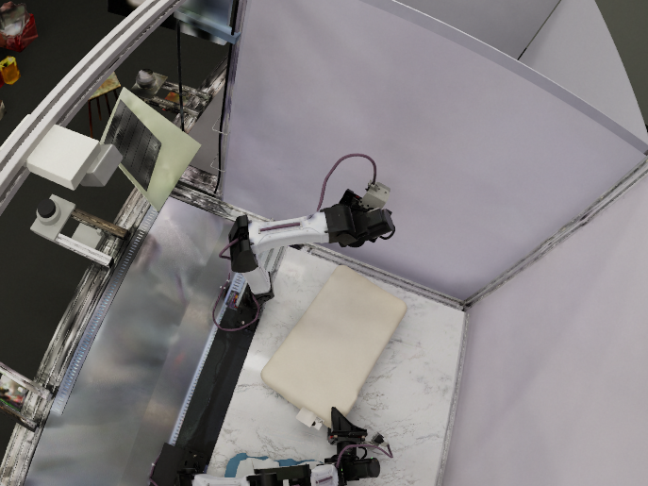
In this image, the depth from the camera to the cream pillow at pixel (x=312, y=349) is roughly 4.2 ft.
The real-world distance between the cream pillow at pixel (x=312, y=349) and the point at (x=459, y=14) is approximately 5.6 ft.
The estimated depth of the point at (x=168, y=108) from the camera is 5.5 ft.
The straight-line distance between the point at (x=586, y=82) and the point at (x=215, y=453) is 5.5 ft.
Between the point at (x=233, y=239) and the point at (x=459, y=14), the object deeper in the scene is the point at (x=459, y=14).
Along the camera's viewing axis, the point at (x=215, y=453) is 3.8 ft out.
